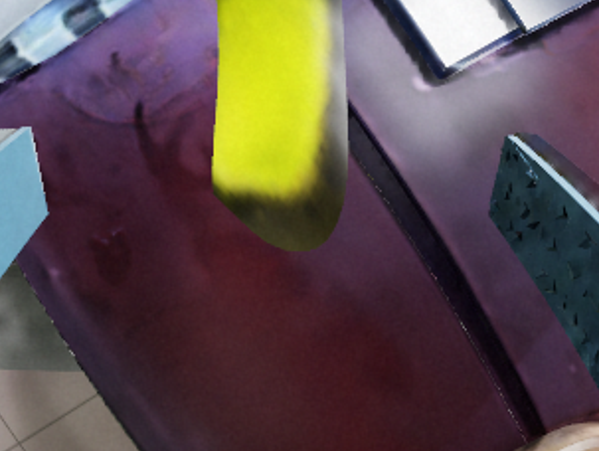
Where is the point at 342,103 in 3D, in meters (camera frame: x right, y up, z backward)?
(0.013, 0.036, -0.146)

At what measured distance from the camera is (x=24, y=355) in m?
0.84

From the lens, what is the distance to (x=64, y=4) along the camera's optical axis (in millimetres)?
258

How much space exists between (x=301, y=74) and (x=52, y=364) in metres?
0.89

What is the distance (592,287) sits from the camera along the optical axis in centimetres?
6.4

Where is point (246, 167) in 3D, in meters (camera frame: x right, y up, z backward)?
(-0.015, 0.017, -0.144)

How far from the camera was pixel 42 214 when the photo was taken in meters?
0.10

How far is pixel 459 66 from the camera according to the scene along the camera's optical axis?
262 mm

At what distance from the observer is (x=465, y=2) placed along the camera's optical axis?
26.0 cm

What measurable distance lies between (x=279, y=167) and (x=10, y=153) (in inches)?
3.06

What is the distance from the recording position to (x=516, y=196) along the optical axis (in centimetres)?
8.9

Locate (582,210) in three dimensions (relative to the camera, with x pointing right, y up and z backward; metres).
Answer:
(0.042, 0.003, -0.067)

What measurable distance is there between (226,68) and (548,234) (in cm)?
10.7

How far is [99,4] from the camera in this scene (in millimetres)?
261

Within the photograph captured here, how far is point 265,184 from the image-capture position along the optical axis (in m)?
0.14
